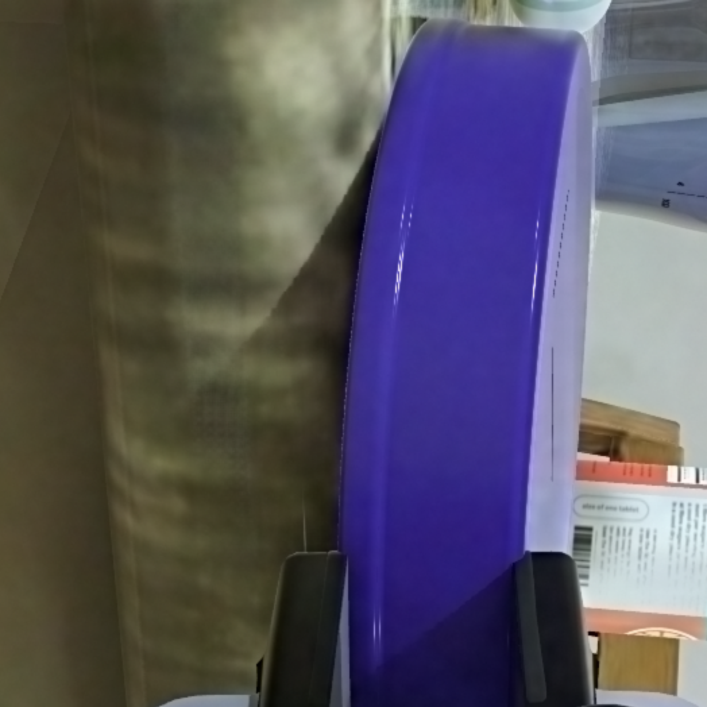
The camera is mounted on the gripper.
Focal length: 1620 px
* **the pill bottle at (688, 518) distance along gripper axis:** 245 mm.
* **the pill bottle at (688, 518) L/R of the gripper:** Right.
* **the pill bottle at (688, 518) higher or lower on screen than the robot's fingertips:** Higher.
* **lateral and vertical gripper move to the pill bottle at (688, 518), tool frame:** Right by 72 mm, down by 113 mm.
